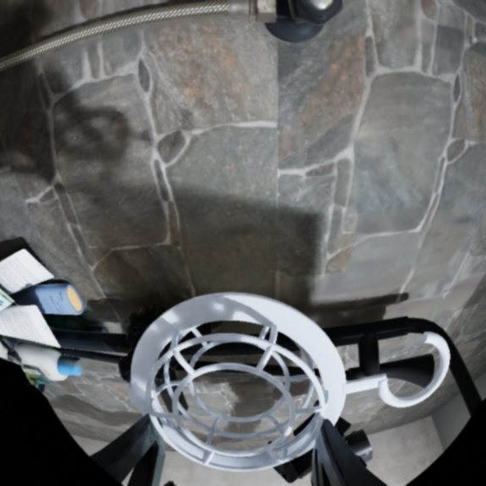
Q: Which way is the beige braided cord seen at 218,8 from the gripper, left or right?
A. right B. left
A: B. left
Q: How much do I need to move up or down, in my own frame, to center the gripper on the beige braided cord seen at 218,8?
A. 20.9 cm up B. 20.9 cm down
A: A. 20.9 cm up
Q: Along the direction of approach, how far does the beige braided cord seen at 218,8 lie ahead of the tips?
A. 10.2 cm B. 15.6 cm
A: A. 10.2 cm
